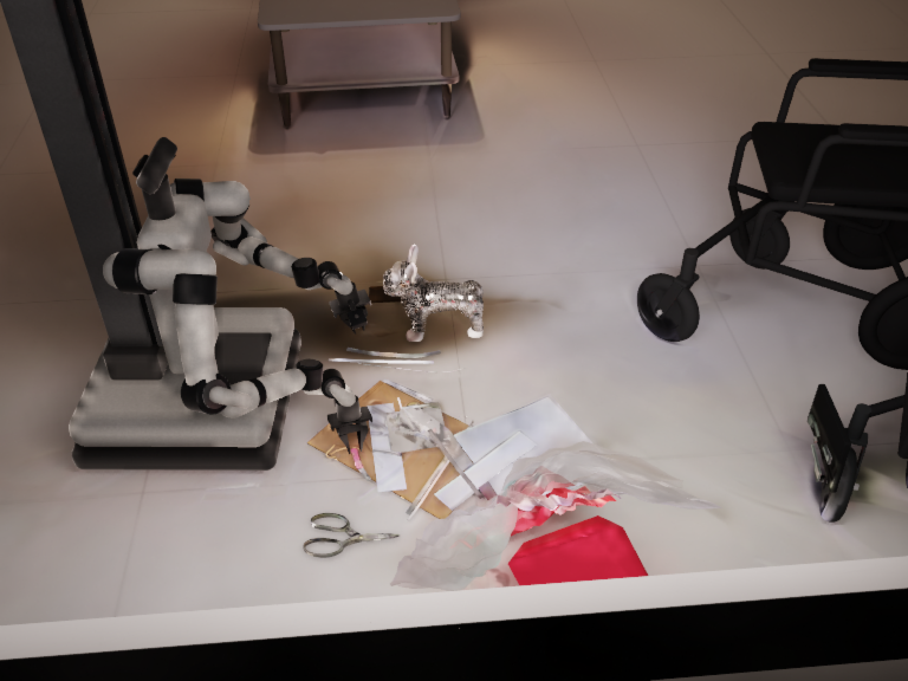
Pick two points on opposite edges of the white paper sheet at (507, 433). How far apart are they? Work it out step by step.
Actual size ≈ 30.8 cm
Edges: (460, 445), (570, 418)
Size in the image = √((570 − 460)² + (445 − 418)²) = 113 px
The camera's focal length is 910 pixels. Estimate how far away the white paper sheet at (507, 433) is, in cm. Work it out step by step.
Depth = focal length × actual size / size in the image = 910 × 30.8 / 113 = 248.0 cm
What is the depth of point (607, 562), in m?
1.854
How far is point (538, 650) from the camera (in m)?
1.073
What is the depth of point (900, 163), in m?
2.366
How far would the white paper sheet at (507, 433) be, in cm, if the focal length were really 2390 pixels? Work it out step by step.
Depth = focal length × actual size / size in the image = 2390 × 30.8 / 113 = 651.4 cm
